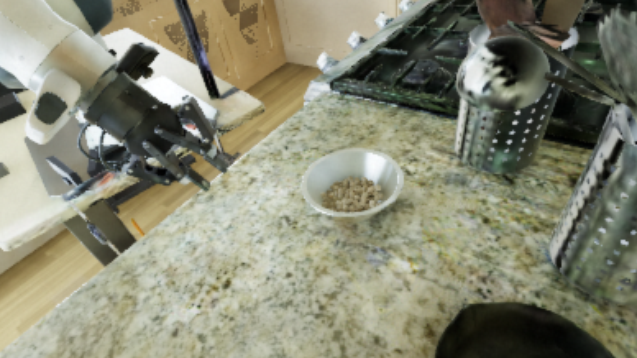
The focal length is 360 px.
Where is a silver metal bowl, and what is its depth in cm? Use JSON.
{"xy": [368, 165], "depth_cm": 53.9}
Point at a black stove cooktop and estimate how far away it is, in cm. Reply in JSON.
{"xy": [339, 84], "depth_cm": 75.9}
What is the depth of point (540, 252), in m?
0.428
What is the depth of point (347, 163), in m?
0.547
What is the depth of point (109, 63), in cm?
40.5
